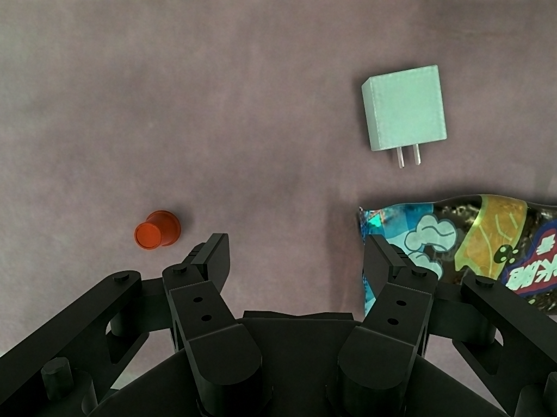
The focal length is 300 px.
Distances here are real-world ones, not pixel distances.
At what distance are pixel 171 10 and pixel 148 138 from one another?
0.098m

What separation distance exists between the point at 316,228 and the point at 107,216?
178mm

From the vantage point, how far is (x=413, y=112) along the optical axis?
0.698 ft

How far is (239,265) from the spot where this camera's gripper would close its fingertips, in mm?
119

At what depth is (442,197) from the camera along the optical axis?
24.6 centimetres

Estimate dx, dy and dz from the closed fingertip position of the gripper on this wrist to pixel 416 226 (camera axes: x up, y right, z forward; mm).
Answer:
(8, 91, 67)

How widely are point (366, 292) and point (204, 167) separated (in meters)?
0.161

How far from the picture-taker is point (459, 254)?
218mm

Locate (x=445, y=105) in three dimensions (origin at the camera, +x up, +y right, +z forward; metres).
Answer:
(0.080, 0.129, 0.235)

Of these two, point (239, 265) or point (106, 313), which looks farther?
point (239, 265)

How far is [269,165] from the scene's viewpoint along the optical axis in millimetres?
246

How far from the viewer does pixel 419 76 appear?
0.686 feet

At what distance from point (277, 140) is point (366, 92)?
0.075 meters

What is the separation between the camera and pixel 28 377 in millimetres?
63

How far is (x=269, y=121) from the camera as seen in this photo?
24.1 centimetres

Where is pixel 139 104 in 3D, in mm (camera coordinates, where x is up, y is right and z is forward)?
(83, -111, 242)

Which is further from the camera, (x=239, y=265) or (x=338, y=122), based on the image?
(x=239, y=265)

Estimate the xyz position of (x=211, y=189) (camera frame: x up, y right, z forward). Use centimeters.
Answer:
(1.6, -5.5, 25.1)

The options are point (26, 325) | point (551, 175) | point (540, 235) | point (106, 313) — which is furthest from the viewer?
point (26, 325)

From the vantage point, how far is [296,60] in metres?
0.233

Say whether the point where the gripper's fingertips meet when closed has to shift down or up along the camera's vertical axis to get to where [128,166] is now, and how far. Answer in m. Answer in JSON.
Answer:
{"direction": "up", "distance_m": 0.057}

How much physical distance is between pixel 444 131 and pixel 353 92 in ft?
0.238

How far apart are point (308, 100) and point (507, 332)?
0.200 meters

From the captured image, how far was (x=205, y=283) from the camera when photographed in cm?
9.0

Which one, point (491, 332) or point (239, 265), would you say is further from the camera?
point (239, 265)

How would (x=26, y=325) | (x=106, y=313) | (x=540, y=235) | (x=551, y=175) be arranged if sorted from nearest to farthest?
(x=106, y=313), (x=540, y=235), (x=551, y=175), (x=26, y=325)

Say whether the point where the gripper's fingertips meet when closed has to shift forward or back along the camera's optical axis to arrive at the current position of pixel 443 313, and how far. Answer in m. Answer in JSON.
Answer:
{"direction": "back", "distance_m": 0.053}
